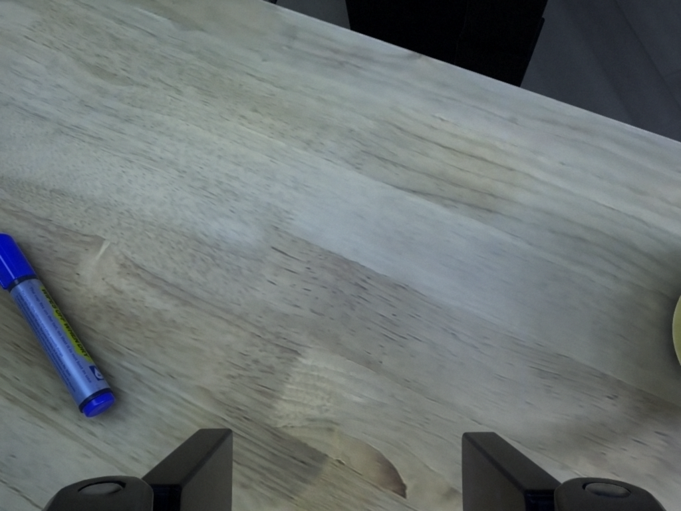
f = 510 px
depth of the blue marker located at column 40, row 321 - 11.5 in
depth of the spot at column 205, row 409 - 11.3 in
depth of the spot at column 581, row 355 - 10.6 in
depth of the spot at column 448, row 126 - 12.1 in
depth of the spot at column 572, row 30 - 40.9 in
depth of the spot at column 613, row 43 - 40.2 in
